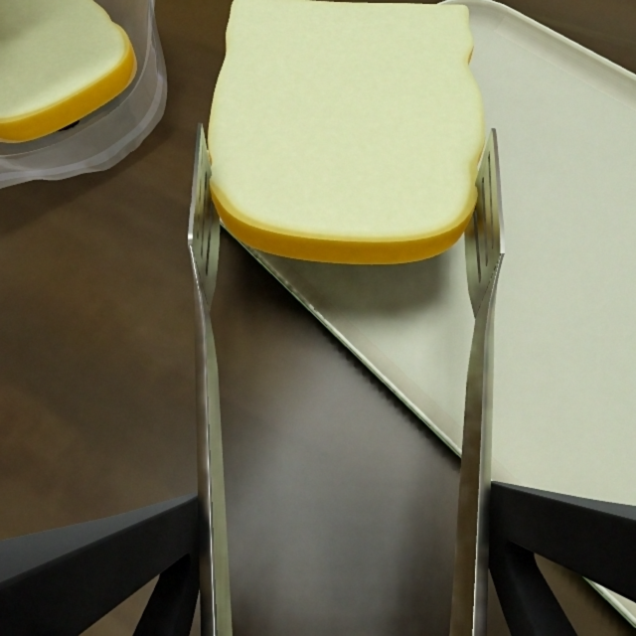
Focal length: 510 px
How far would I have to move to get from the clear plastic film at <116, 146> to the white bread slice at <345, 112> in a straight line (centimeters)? 13.3
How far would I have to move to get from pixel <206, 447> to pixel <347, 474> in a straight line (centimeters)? 9.8
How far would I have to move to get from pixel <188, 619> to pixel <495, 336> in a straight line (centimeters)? 15.9
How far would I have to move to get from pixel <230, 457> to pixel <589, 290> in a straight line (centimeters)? 16.8
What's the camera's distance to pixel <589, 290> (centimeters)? 22.1
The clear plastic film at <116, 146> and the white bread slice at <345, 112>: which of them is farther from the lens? clear plastic film
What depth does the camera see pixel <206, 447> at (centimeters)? 10.4
